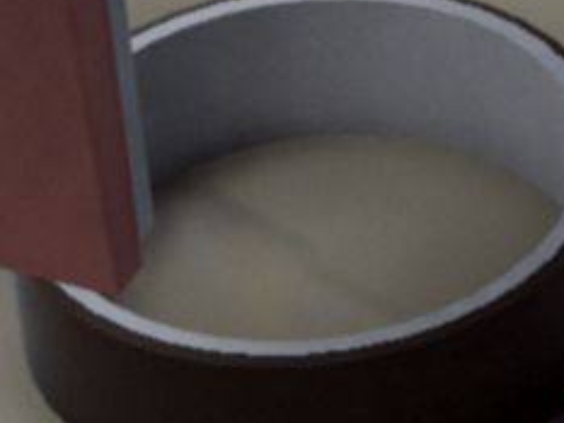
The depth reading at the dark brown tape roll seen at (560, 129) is 0.596 metres.
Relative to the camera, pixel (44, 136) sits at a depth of 0.533 metres.
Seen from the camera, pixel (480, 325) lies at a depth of 0.571 metres.
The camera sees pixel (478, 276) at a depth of 0.597 metres.
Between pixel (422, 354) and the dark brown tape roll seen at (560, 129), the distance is 0.034 metres.
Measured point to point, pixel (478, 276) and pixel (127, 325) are 0.036 metres apart.
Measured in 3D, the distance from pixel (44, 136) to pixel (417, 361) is 0.049 metres.
